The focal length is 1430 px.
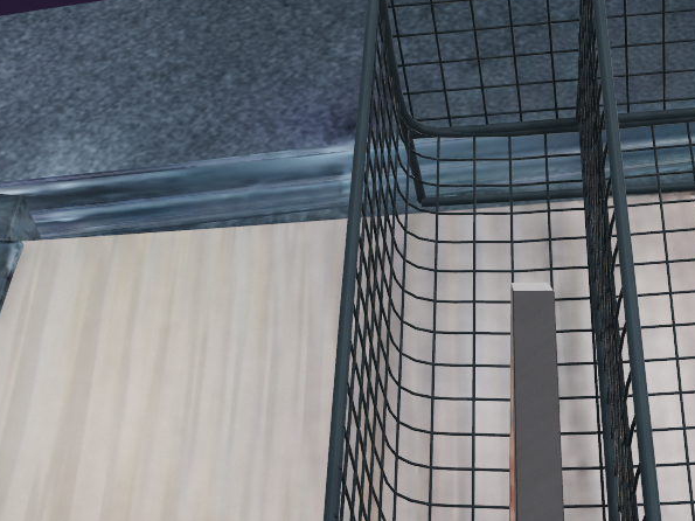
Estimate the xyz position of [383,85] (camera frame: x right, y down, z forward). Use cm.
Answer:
(1.2, -5.6, 45.9)

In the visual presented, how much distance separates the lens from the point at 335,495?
327mm

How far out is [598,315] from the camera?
0.44m

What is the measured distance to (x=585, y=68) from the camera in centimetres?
44.4

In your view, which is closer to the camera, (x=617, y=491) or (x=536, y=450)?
(x=536, y=450)

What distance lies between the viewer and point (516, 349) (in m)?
0.23

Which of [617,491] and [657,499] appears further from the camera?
[617,491]

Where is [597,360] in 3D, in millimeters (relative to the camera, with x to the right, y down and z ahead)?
(75, 30, 427)

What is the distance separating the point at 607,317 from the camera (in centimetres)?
36.4

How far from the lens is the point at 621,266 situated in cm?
32.3

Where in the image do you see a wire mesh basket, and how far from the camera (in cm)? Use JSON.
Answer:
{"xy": [600, 290], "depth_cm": 39.8}

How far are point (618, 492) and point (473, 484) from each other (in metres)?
0.05

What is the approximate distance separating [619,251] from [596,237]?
0.09 metres

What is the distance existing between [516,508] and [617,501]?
19.3 centimetres

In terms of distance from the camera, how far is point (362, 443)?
367 mm

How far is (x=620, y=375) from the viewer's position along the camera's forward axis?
31.5cm

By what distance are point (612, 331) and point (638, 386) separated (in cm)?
4.1

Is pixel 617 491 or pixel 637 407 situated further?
pixel 617 491
